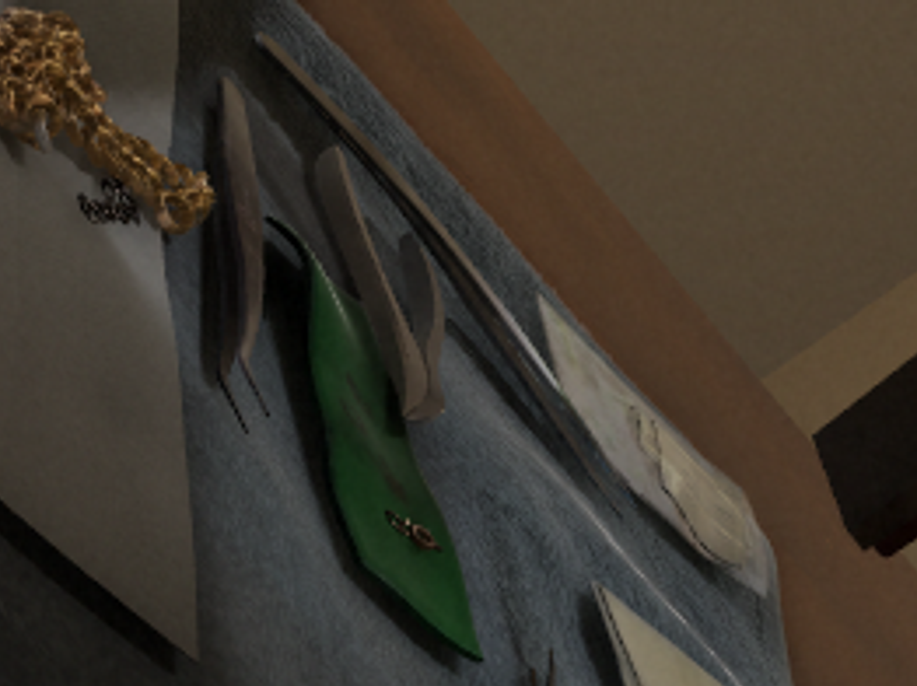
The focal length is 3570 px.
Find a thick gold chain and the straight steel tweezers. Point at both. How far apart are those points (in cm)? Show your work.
Thick gold chain: at (12, 50), depth ≈ 55.4 cm
Straight steel tweezers: at (460, 271), depth ≈ 73.4 cm
Gap in the image plane ≈ 5.4 cm
Depth gap = 73.4 - 55.4 = 18.0 cm
Straight-line distance = sqrt(gap in the image plane^2 + depth gap^2) = sqrt(5.4^2 + 18.0^2) = 18.8 cm
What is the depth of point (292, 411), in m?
0.606
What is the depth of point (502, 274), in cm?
78.5
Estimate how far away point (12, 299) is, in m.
0.499
